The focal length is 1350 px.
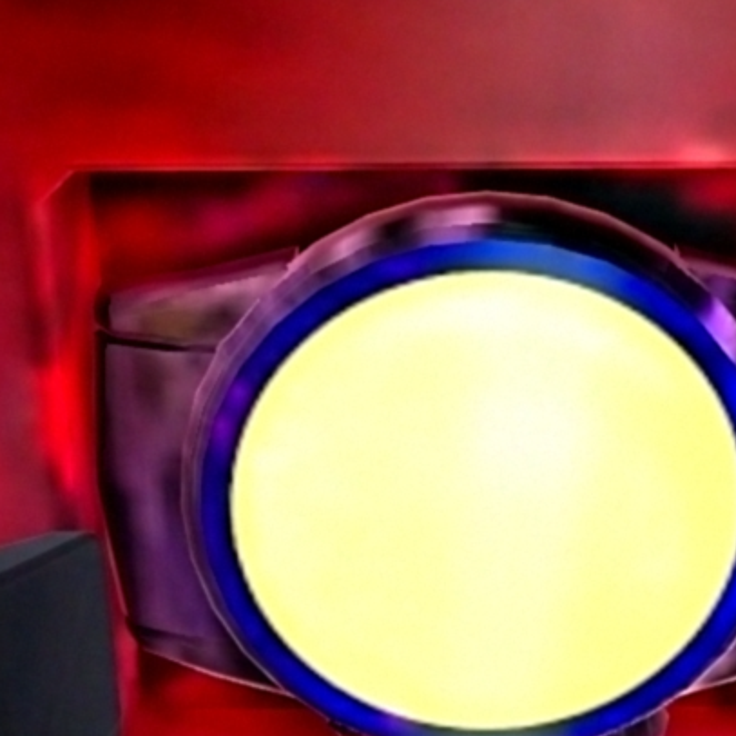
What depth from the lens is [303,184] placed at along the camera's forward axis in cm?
9.5

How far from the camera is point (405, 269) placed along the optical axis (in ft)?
0.28

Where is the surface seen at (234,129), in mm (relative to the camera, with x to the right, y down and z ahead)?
(-8, -14, 81)

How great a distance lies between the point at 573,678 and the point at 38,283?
4.6cm

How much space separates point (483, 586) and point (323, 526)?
0.039 feet

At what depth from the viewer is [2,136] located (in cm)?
8.3

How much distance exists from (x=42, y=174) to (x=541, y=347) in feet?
0.11

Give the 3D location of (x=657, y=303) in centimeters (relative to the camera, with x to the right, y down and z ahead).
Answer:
(1.8, -0.4, 8.5)

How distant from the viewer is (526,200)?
0.283 ft

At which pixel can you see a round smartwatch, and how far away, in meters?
[479, 445], 0.089 meters

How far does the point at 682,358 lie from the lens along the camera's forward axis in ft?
0.28

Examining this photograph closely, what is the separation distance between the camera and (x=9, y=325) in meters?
0.09

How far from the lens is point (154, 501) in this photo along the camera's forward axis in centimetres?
9.5

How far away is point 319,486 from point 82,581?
0.02 metres

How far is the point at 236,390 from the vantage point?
0.292ft
